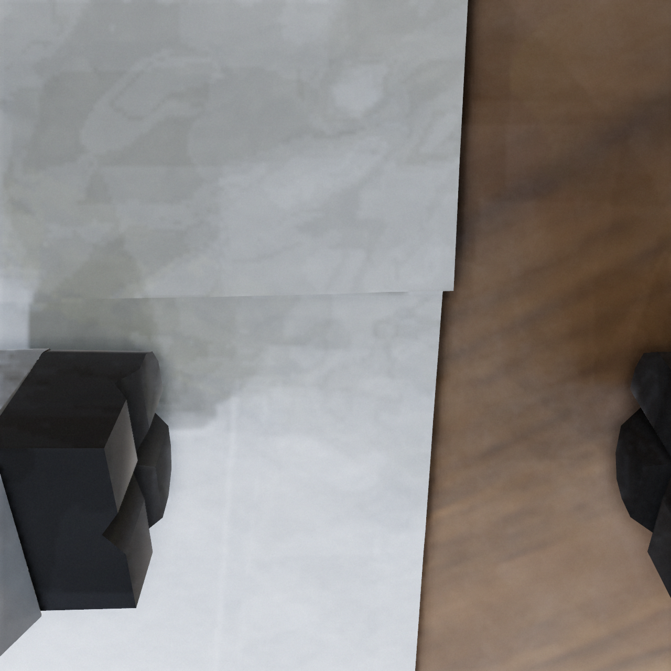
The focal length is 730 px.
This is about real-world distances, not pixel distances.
Q: How far apart, point to point, are the spot at (620, 22) and the spot at (415, 96)?
A: approx. 1.8 cm
Q: Out of the spot at (208, 571) and the spot at (372, 142), which one is the farther away?
A: the spot at (208, 571)
Q: Which is further off, the spot at (450, 636) or the spot at (233, 406)?
A: the spot at (450, 636)
Q: how far is it the spot at (208, 571) to the spot at (493, 355)
A: approx. 4.4 cm
